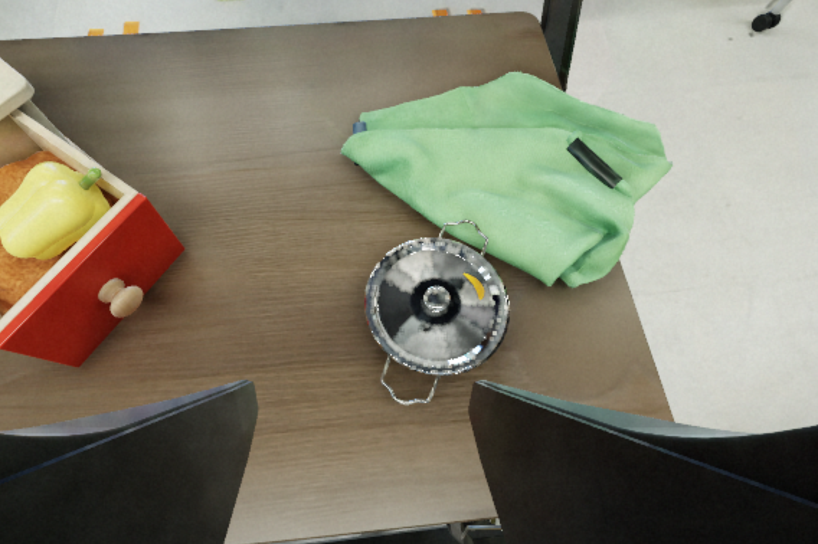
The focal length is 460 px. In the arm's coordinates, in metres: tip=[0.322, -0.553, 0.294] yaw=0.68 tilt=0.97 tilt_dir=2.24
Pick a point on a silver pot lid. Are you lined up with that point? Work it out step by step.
Silver pot lid: pixel (432, 305)
Spot straight below the gripper: (356, 429)
Offset right in the picture: about 0.050 m
Offset up in the picture: about 0.076 m
Picture right, in the arm's axes = (cos(yaw), sin(yaw)) = (cos(0.68), sin(0.68)) = (0.778, 0.629)
Picture up, in the arm's axes = (-sin(yaw), cos(yaw)) = (-0.629, 0.778)
Move = offset right * picture right + offset up * picture up = 0.050 * (0.778, 0.629) + 0.076 * (-0.629, 0.778) = (-0.009, 0.091) m
New position = tip + move = (0.322, -0.553) + (-0.009, 0.091) = (0.313, -0.462) m
Distance to move = sqrt((-0.009)^2 + 0.091^2) = 0.091 m
Lined up (within 0.02 m)? 0.091 >= 0.02, so no
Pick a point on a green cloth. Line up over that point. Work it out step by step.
Green cloth: pixel (450, 153)
Spot straight below the gripper: (356, 429)
Offset right in the picture: about 0.079 m
Offset up in the picture: about 0.219 m
Picture right, in the arm's axes = (cos(yaw), sin(yaw)) = (cos(0.68), sin(0.68)) = (0.778, 0.629)
Picture up, in the arm's axes = (-sin(yaw), cos(yaw)) = (-0.629, 0.778)
Move = offset right * picture right + offset up * picture up = 0.079 * (0.778, 0.629) + 0.219 * (-0.629, 0.778) = (-0.076, 0.220) m
New position = tip + move = (0.322, -0.553) + (-0.076, 0.220) = (0.246, -0.333) m
Distance to move = sqrt((-0.076)^2 + 0.220^2) = 0.233 m
Already lined up (within 0.02 m)? 0.233 >= 0.02, so no
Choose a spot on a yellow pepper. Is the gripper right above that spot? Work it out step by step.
Yellow pepper: pixel (42, 229)
Spot straight below the gripper: (356, 429)
Offset right in the picture: about -0.186 m
Offset up in the picture: about 0.108 m
Picture right, in the arm's axes = (cos(yaw), sin(yaw)) = (cos(0.68), sin(0.68)) = (0.778, 0.629)
Picture up, in the arm's axes = (-sin(yaw), cos(yaw)) = (-0.629, 0.778)
Move = offset right * picture right + offset up * picture up = -0.186 * (0.778, 0.629) + 0.108 * (-0.629, 0.778) = (-0.213, -0.033) m
New position = tip + move = (0.322, -0.553) + (-0.213, -0.033) = (0.109, -0.586) m
Distance to move = sqrt((-0.213)^2 + (-0.033)^2) = 0.216 m
Lined up (within 0.02 m)? 0.216 >= 0.02, so no
